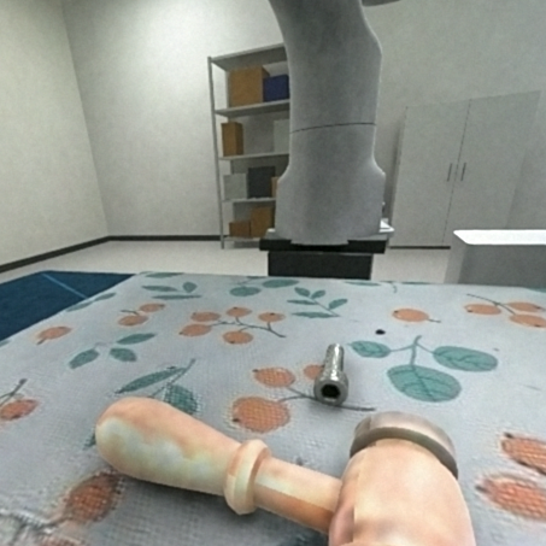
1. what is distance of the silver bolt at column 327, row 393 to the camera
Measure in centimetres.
approx. 15.7 centimetres
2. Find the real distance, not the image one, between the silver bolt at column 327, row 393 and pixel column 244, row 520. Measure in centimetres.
approx. 7.2 centimetres
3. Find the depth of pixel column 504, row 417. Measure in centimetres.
approx. 15.4 centimetres
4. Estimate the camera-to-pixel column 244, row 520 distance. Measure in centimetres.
approx. 9.8 centimetres
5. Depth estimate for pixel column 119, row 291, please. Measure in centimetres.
approx. 33.6 centimetres
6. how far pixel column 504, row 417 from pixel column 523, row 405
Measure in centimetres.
approx. 1.6 centimetres
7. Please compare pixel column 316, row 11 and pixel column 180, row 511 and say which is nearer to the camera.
pixel column 180, row 511
